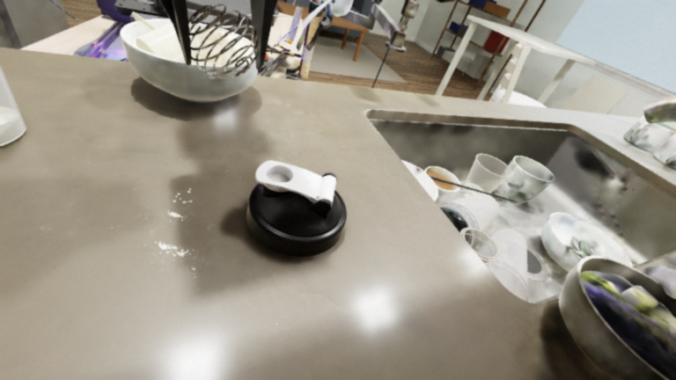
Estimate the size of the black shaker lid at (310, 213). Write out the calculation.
True size ~ 9.2 cm
Opposite edges: (248, 201), (345, 221)
Size in pixels = sqrt((345 - 248)**2 + (221 - 201)**2) = 99 px
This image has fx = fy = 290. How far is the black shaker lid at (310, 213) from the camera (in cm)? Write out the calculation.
Distance = focal length * true size / size in pixels = 290 * 9.2 / 99 = 26.9 cm
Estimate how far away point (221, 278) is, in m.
0.223
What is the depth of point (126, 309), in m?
0.191
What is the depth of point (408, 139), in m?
0.625
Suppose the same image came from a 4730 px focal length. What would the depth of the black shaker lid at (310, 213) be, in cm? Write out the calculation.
Distance = focal length * true size / size in pixels = 4730 * 9.2 / 99 = 439.6 cm
